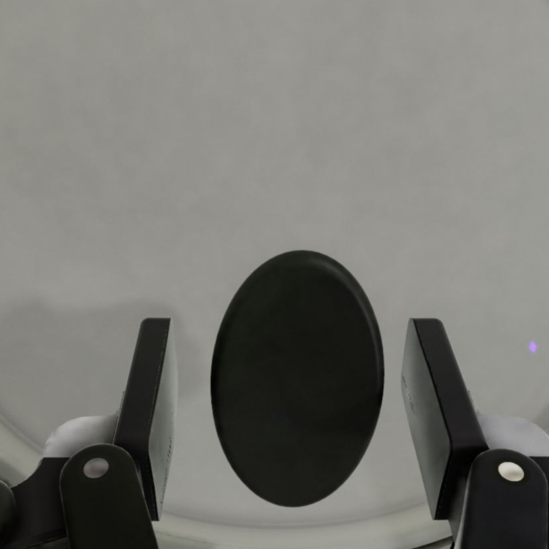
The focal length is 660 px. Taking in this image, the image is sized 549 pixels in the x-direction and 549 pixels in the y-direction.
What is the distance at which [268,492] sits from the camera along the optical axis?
0.147m

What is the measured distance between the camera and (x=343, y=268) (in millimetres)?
122

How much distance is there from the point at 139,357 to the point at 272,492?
0.044 metres

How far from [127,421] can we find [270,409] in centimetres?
3.1

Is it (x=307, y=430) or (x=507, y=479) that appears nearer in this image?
(x=507, y=479)

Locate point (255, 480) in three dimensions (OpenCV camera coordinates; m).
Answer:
(-0.004, 0.045, 0.145)

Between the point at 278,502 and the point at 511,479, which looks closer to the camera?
the point at 511,479

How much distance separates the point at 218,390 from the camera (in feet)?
0.437

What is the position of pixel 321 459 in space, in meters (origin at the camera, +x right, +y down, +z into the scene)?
(0.010, 0.040, 0.143)

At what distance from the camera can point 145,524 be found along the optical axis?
98 millimetres

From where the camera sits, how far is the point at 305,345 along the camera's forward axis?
0.128 meters

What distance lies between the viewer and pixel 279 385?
0.133m

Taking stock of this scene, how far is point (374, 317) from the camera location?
127mm

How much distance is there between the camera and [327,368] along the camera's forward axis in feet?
0.430

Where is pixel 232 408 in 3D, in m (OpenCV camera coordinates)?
(-0.009, 0.027, 0.135)

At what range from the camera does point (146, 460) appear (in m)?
0.115

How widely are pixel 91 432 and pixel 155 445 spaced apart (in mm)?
12

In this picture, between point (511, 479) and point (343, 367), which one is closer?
point (511, 479)

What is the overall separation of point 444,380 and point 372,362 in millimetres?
14
